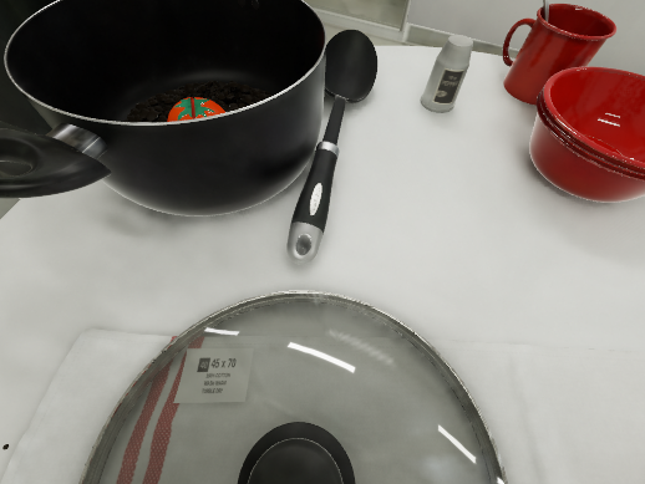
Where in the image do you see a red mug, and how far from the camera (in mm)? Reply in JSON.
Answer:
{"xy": [565, 23], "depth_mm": 409}

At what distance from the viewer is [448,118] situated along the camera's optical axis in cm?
39.3

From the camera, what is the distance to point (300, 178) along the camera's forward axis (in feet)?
1.055

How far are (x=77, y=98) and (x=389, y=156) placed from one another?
12.60 inches

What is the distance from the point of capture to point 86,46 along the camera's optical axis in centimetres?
31.1

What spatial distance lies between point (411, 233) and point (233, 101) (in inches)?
10.63

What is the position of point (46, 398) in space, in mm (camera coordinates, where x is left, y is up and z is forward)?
(186, -107, 188)

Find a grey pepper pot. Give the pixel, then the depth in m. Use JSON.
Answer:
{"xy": [445, 90], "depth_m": 0.378}

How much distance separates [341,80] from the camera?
419 millimetres

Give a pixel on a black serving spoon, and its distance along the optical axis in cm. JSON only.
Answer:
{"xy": [348, 60], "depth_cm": 42.4}

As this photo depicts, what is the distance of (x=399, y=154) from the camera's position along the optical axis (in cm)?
35.0

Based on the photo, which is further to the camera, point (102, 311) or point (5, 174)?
point (5, 174)

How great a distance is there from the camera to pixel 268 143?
0.235 metres

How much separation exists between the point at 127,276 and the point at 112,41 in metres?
0.255

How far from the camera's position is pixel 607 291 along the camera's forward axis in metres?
0.256

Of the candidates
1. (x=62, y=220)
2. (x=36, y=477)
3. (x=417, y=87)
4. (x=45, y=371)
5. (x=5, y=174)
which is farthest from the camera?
(x=5, y=174)

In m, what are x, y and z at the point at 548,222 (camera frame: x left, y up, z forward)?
(-0.226, 0.017, 0.300)

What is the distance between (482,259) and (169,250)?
28.2 cm

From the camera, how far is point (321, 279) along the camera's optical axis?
25.2cm

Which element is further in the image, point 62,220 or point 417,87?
point 417,87

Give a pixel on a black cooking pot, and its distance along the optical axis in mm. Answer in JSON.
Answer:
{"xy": [227, 23], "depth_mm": 362}
